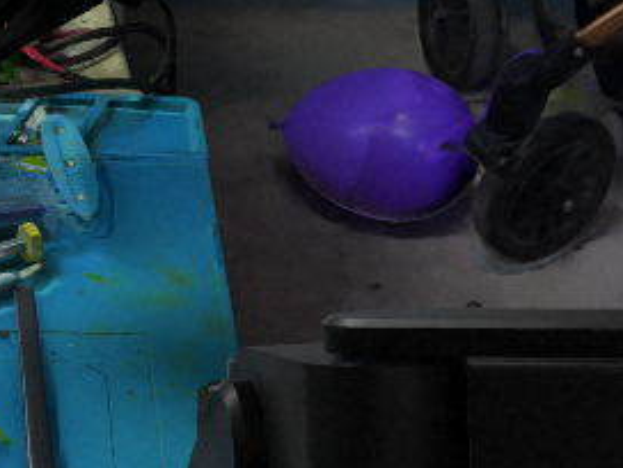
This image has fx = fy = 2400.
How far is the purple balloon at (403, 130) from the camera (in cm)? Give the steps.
Actual size ≈ 17.2 cm
Opposite edges: (318, 191), (458, 93)
Apparent size = sqrt((458 - 318)^2 + (191 - 93)^2) = 171 px
Distance from the camera = focal length * actual size / apparent size = 2400 * 17.2 / 171 = 241.4 cm
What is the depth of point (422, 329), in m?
0.618
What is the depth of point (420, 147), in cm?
237.0
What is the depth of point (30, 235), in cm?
109.0
